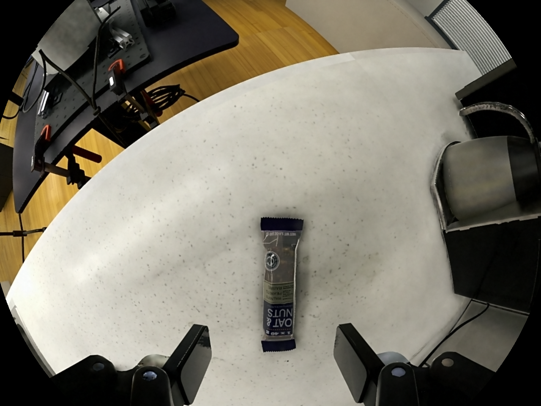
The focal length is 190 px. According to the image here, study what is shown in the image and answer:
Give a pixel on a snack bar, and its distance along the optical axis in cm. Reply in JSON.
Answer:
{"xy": [282, 248], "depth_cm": 19.2}

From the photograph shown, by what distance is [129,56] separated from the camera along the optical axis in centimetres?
20.1

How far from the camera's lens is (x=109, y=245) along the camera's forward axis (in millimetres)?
183

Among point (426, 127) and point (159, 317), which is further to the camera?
point (426, 127)

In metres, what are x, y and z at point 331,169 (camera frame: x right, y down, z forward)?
(0.073, -0.040, 0.224)

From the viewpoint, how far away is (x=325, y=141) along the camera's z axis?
0.744 ft

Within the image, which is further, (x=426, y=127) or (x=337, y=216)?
(x=426, y=127)

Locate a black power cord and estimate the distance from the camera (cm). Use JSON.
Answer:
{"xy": [427, 357], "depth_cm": 18.6}

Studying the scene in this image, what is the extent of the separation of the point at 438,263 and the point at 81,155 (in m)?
0.745

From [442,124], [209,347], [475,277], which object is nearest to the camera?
[209,347]

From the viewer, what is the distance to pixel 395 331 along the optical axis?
0.220 metres

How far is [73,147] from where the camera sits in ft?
0.797

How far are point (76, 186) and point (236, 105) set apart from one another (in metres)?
1.560

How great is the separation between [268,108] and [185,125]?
0.104 meters

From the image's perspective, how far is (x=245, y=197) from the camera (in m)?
0.209

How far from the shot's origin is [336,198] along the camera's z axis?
222 millimetres

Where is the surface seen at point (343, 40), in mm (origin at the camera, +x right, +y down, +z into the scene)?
(604, -1335, 1126)

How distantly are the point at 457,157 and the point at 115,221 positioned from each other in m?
0.511

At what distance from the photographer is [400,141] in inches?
9.62
